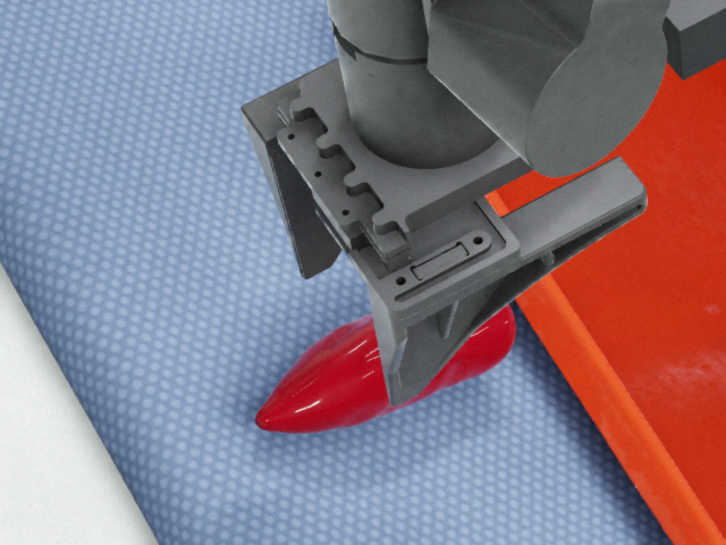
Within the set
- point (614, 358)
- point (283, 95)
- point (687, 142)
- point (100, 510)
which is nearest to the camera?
point (283, 95)

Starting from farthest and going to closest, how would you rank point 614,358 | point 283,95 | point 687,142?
point 687,142, point 614,358, point 283,95

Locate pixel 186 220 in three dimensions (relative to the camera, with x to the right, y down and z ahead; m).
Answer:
(-0.072, -0.021, 1.115)

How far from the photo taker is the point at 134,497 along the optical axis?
1.051m

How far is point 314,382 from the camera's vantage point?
1.048m

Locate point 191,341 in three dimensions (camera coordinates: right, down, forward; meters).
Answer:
(-0.068, 0.027, 1.074)

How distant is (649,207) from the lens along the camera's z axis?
125.2cm

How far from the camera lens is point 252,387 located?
3.521 feet

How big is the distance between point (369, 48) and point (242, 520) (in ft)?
0.764

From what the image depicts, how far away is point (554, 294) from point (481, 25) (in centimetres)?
34.2

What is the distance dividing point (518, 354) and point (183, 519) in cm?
19.2

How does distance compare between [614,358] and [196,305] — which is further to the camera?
[614,358]

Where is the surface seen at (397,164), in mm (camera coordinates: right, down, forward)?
(12, -37, 918)

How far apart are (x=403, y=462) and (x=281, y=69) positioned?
0.684 ft

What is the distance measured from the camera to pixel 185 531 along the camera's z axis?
1.029 m

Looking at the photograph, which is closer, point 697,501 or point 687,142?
point 697,501

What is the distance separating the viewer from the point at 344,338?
3.479 feet

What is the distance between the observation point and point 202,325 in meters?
1.082

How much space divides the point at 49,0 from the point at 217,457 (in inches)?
9.25

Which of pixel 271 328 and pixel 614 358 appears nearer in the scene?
pixel 271 328

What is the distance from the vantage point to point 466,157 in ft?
2.998

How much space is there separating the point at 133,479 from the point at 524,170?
223mm

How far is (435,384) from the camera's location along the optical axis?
1084mm
